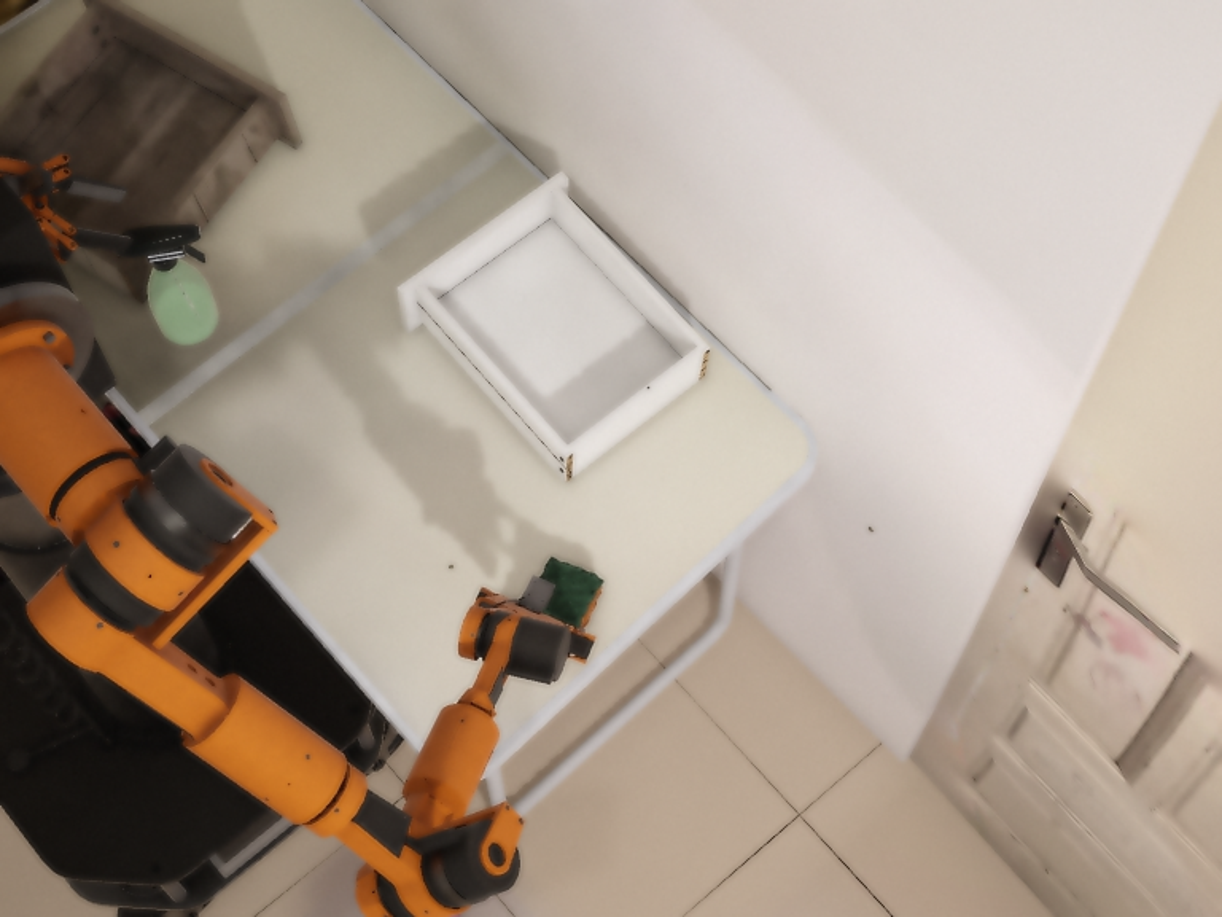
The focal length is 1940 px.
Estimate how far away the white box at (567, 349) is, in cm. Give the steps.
Physical size ≈ 30.8 cm
Opposite edges: (471, 234), (634, 429)
Size in the image = √((634 - 471)² + (429 - 234)²) = 254 px
Depth = focal length · physical size / size in the image = 1940 · 30.8 / 254 = 235.2 cm
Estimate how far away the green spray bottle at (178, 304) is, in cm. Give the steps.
Physical size ≈ 7.4 cm
Opposite edges: (153, 314), (211, 292)
Size in the image = √((211 - 153)² + (314 - 292)²) = 62 px
Depth = focal length · physical size / size in the image = 1940 · 7.4 / 62 = 231.5 cm
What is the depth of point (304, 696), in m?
2.49
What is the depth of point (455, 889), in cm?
154.7
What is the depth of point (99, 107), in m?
2.51
